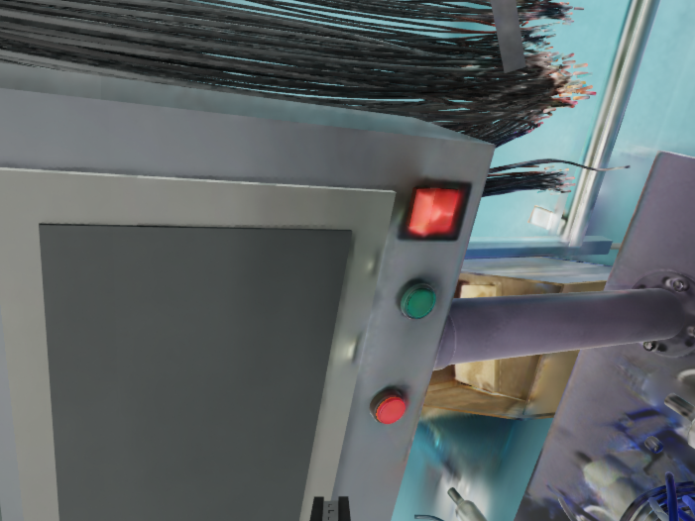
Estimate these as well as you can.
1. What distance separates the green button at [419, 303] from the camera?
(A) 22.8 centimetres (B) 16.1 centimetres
(A)
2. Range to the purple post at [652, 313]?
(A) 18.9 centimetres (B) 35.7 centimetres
(B)
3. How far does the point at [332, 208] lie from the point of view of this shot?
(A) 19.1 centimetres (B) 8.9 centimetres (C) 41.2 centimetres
(A)
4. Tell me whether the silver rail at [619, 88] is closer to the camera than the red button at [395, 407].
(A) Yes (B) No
(B)
